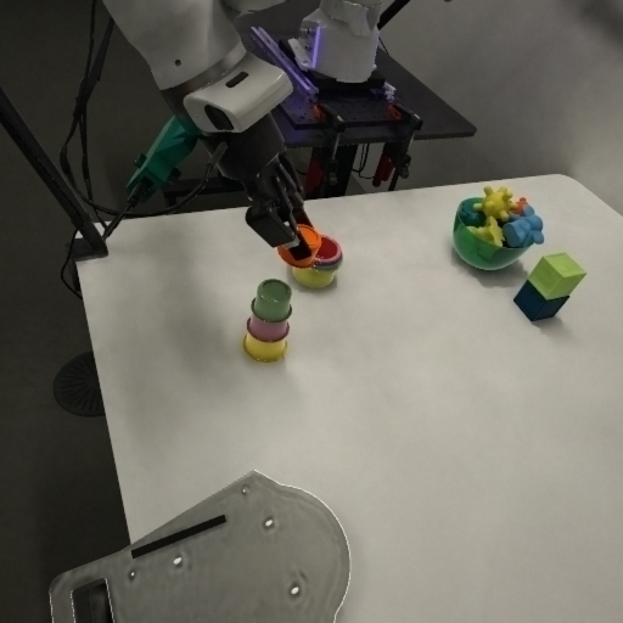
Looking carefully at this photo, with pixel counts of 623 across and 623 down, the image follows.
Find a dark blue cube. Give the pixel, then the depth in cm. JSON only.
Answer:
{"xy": [539, 312], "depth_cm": 81.8}

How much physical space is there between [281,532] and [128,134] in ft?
6.824

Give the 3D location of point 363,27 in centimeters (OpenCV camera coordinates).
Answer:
(10.2, -55.8, 93.7)

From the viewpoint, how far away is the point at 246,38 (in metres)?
1.176

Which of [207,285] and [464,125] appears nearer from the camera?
[207,285]

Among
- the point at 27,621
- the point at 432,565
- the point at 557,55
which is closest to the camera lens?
the point at 432,565

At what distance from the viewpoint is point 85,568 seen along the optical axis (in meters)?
0.453

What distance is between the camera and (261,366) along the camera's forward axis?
66.9 centimetres

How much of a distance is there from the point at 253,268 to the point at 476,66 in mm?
1142

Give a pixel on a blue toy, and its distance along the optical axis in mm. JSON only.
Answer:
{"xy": [512, 235], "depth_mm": 830}

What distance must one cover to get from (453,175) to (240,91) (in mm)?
1410

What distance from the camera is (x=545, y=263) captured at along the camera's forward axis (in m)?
0.787

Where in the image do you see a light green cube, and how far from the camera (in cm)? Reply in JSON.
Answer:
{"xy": [554, 282], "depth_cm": 77.8}

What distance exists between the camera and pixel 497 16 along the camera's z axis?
4.526 ft

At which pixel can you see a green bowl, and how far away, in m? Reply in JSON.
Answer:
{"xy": [462, 239], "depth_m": 0.868}

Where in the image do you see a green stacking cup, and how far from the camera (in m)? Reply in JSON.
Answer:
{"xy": [276, 304], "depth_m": 0.603}

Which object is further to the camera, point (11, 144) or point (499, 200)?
point (11, 144)

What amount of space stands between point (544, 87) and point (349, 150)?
25.22 inches

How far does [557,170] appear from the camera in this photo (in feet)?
4.258

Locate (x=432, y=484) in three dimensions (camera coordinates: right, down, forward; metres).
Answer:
(0.151, 0.217, 0.596)

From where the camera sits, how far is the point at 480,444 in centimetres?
64.9

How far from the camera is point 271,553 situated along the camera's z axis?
0.492 metres
